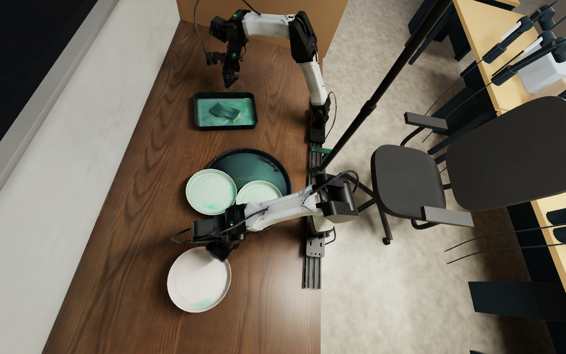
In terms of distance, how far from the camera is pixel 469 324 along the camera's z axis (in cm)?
164.5

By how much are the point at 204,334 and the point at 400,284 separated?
145.4cm

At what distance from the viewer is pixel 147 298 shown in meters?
0.74

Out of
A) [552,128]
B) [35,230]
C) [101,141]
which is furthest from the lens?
[552,128]

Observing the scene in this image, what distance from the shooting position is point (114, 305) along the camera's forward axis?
0.72 m

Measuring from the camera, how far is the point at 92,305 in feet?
2.33

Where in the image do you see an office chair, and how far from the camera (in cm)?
(397, 171), 146.1 cm

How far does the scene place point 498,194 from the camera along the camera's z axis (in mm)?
1150

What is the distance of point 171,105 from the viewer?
1042 millimetres

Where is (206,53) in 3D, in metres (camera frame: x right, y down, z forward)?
(-0.292, -0.469, 0.896)

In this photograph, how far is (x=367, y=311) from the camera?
1554 millimetres

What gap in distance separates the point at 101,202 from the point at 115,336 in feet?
1.39

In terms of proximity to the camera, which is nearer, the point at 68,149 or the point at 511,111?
the point at 68,149

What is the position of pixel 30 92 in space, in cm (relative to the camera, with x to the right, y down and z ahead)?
(-58.4, -19.6, 54.4)

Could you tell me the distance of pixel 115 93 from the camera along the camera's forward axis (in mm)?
806

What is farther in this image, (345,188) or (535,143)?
(535,143)

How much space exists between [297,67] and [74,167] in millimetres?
1087

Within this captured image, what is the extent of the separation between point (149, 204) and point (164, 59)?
2.400 ft

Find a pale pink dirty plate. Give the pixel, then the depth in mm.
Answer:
(208, 274), 741 mm
